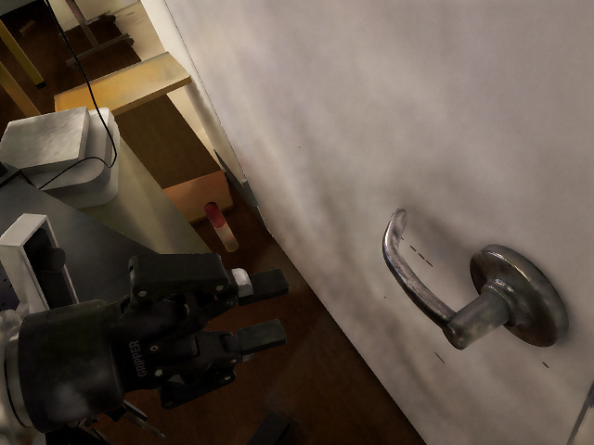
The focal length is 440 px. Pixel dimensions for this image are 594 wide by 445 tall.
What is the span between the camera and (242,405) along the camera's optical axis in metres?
1.306

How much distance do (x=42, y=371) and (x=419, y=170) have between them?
323mm

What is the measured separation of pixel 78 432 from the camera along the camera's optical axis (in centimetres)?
67.6

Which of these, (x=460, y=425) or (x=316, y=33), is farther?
(x=460, y=425)

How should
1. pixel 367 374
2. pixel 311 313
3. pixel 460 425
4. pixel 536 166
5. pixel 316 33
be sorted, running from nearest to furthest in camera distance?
pixel 536 166
pixel 316 33
pixel 460 425
pixel 367 374
pixel 311 313

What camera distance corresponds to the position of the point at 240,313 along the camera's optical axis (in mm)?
1547

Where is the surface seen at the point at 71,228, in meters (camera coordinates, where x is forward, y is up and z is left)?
(0.779, -0.011, 0.398)

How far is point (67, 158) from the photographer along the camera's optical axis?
44.12 inches

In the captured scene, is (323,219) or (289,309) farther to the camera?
(289,309)

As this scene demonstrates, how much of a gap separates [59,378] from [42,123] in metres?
1.294

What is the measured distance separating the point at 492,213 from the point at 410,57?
0.131m

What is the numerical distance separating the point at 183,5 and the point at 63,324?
0.876 m

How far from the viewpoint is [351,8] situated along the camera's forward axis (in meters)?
0.357

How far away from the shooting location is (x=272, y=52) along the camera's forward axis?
0.590 metres

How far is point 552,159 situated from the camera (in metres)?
0.250

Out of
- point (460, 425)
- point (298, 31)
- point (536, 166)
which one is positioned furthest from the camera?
point (460, 425)

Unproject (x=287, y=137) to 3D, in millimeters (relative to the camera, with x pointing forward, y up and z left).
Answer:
(753, 145, 17)

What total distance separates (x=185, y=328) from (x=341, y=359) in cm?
110.9

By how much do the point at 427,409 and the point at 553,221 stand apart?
2.351ft

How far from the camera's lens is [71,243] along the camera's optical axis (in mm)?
748

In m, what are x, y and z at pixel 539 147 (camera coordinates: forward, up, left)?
(0.254, 0.043, -0.140)

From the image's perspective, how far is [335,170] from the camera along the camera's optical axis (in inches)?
24.03

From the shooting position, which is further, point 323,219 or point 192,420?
point 192,420
